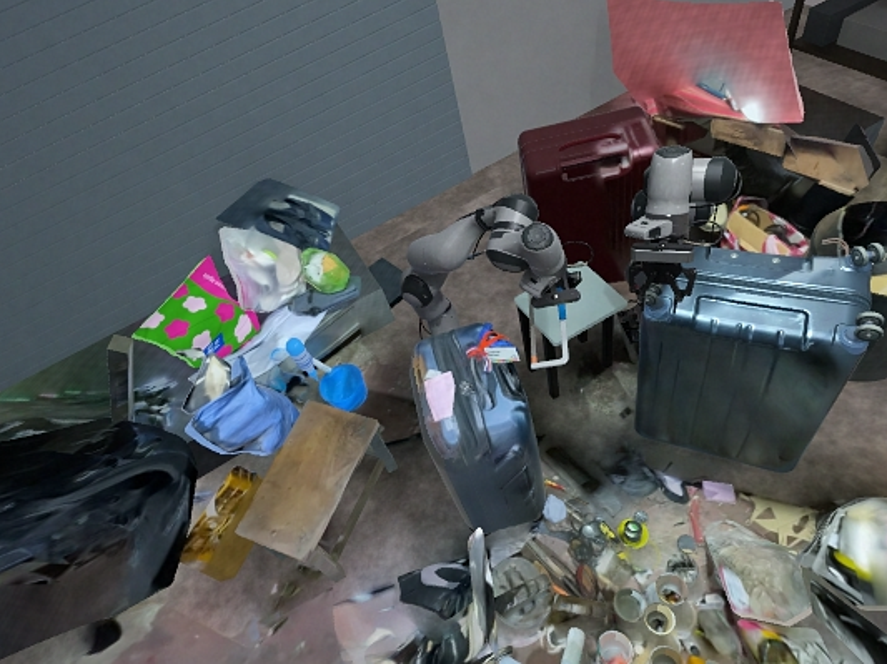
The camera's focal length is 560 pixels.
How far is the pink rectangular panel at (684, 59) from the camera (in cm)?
206.9
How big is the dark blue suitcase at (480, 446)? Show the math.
Physical size ≈ 64.2 cm
Endpoints: (456, 328), (498, 530)
Size in the image = √((498 - 456)² + (530 - 328)²) = 206 px
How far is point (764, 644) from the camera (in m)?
1.43
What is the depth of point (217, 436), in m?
1.86
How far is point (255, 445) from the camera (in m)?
1.92
